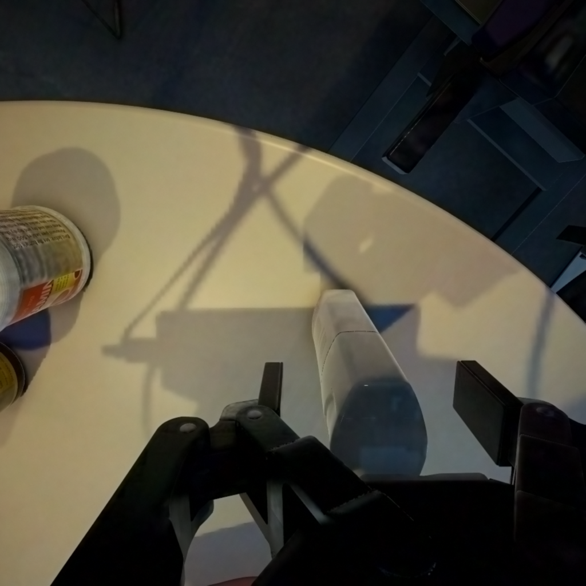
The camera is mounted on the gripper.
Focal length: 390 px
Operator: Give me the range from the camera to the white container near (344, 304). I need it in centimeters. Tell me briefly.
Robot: The camera is 19.1 centimeters from the white container near (344, 304).
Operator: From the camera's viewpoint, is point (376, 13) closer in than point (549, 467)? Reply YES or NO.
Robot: NO
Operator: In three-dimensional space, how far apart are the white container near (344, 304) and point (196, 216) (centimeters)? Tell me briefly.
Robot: It's about 9.6 centimeters.
